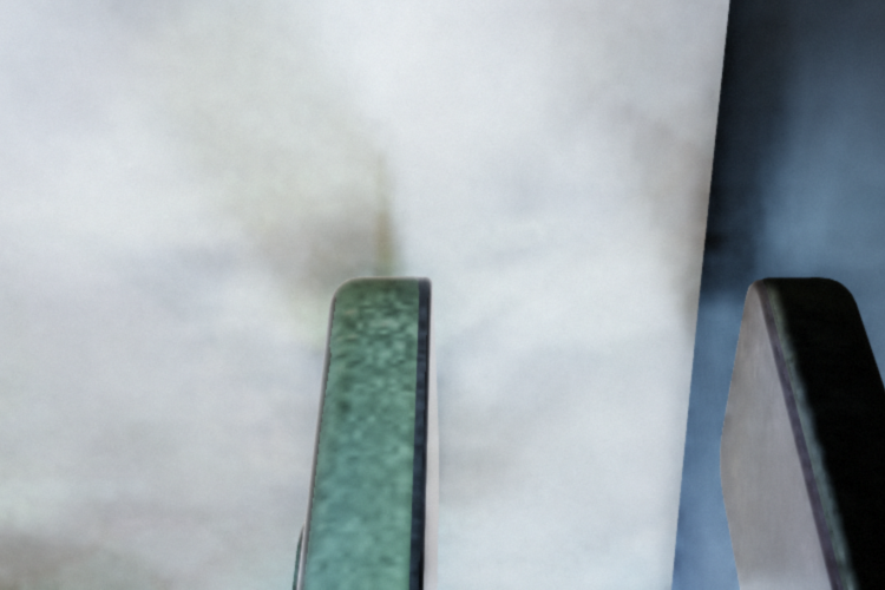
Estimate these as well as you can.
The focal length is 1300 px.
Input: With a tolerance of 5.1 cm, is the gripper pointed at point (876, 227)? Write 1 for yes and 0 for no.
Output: 1
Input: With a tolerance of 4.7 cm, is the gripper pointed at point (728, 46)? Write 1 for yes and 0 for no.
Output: 1
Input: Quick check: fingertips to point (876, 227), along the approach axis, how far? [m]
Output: roughly 0.007 m
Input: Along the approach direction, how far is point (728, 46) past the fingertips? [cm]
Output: roughly 0.7 cm
